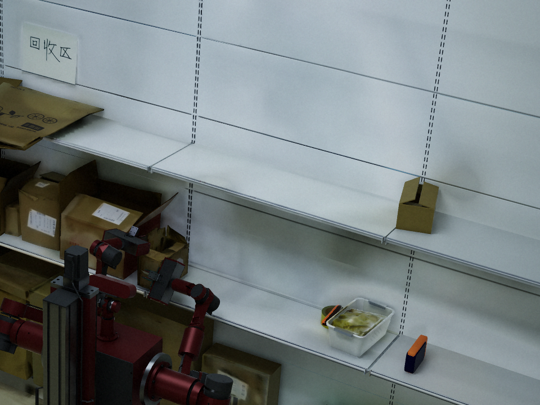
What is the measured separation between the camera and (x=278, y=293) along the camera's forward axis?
14.798 feet

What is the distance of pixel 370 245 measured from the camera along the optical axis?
13.940ft

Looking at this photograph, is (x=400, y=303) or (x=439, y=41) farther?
(x=400, y=303)

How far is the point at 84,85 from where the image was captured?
462.1 cm

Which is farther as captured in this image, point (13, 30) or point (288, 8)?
point (13, 30)

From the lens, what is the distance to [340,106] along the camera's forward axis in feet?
13.500

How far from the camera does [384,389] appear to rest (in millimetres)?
4432

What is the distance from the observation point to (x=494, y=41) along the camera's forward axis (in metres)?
3.774

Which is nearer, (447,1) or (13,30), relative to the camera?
(447,1)

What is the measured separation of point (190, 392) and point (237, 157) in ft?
3.364

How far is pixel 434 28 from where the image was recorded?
3854 millimetres

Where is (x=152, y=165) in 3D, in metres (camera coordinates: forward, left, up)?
(4.249, 0.415, 0.132)

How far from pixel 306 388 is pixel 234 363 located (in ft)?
0.968

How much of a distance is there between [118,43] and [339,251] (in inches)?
44.61

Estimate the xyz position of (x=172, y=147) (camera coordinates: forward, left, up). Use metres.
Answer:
(4.413, 0.357, 0.204)

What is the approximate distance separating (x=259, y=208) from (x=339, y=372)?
68.8 centimetres

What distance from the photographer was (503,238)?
392.6 cm

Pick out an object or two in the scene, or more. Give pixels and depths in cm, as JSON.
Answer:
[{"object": "white paper sign", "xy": [58, 62], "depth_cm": 463.0}, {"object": "white plastic basket", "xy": [347, 342], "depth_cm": 413.3}]
